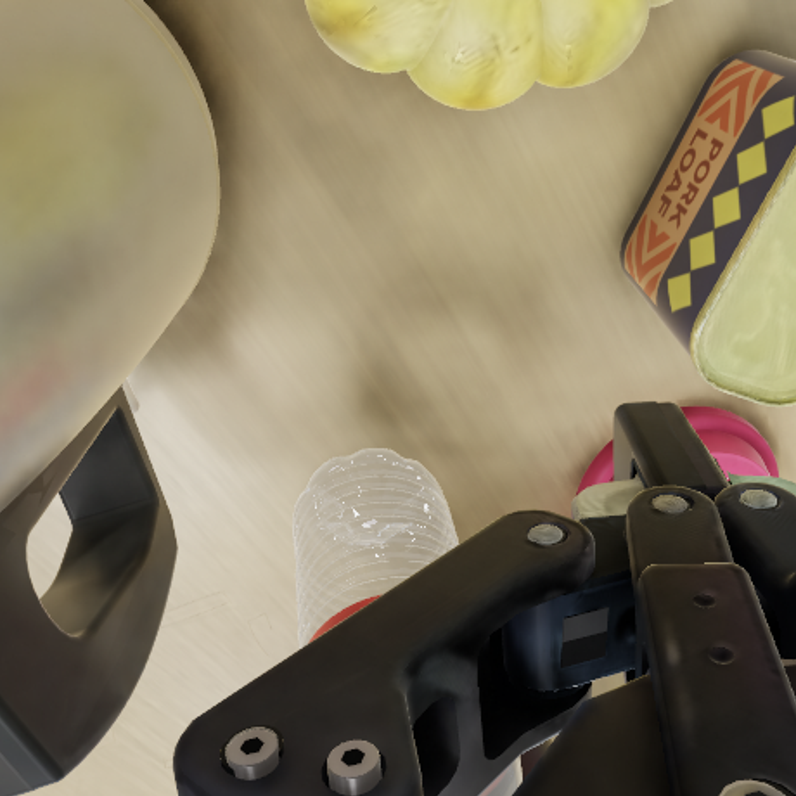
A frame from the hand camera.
- approach-axis distance from the fingertips to the spot at pixel [35, 120]: 0.046 metres.
- the spot at pixel [4, 232] camera depth: 0.167 metres.
- side offset from the fingertips to the spot at pixel [35, 120]: 0.119 metres to the left.
- the spot at pixel [4, 232] lateral side vs the fingertips: Left.
